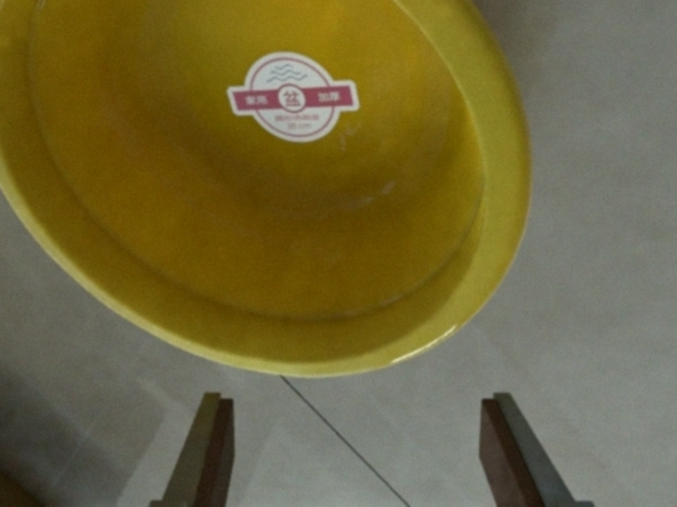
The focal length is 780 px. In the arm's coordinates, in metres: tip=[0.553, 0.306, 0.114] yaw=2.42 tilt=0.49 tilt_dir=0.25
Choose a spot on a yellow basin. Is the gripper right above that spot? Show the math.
Yellow basin: pixel (268, 170)
Where the gripper would land: (468, 73)
Error right in the picture ≈ -0.137 m
Error up in the picture ≈ -0.154 m
Picture right, in the arm's axes = (cos(yaw), sin(yaw)) = (cos(2.42), sin(2.42)) = (-0.751, 0.661)
Picture up, in the arm's axes = (-sin(yaw), cos(yaw)) = (-0.661, -0.751)
Move = error right * picture right + error up * picture up = -0.137 * (-0.751, 0.661) + (-0.154) * (-0.661, -0.751) = (0.205, 0.025) m
Target = tip + move = (0.553, 0.306) + (0.205, 0.025) = (0.758, 0.331) m
Distance to move = sqrt(0.205^2 + 0.025^2) = 0.207 m
Lined up (within 0.02 m)? 0.207 >= 0.02, so no
